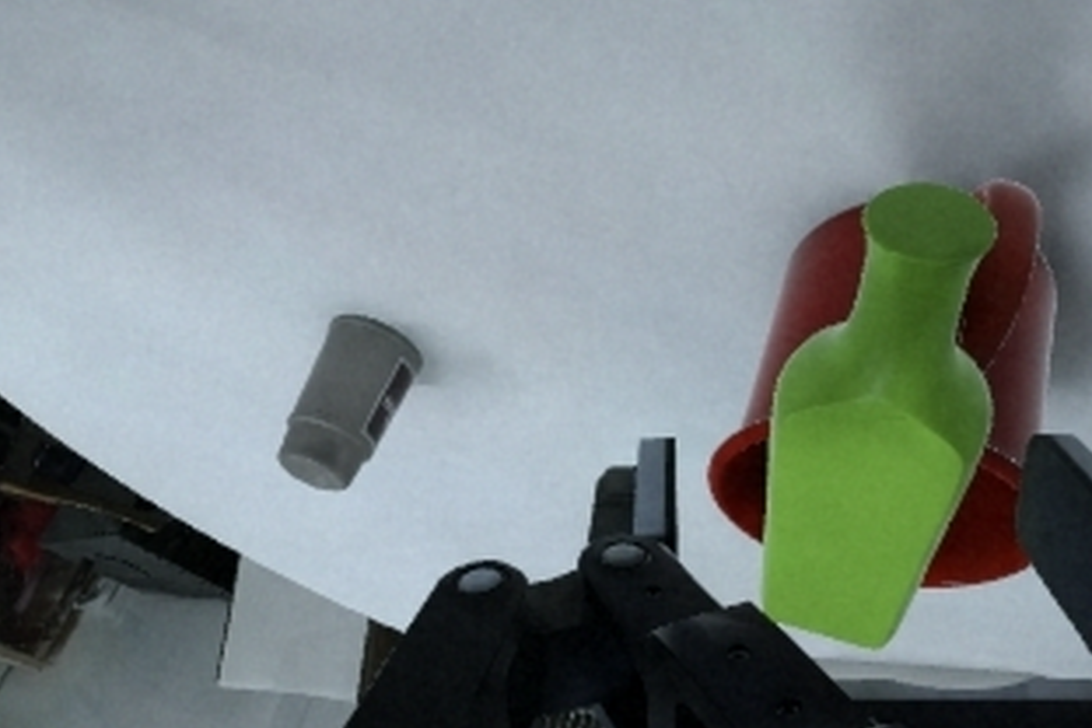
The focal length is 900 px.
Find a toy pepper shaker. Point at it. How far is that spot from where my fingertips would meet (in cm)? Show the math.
Where the fingertips would meet: pixel (840, 474), depth ≈ 16.8 cm
Toy pepper shaker: pixel (327, 453), depth ≈ 36.7 cm
Forward = object depth - fingertip depth = 36.7 - 16.8 = 19.9 cm
Right of the fingertips ≈ -16.7 cm
Down from the fingertips ≈ -1.4 cm
Total distance = √(forward² + right² + down²) = √(19.9² + (-16.7)² + (-1.4)²) = 26.0 cm
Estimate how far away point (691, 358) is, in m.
0.348
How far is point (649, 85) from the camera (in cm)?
24.2
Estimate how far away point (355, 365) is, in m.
0.379
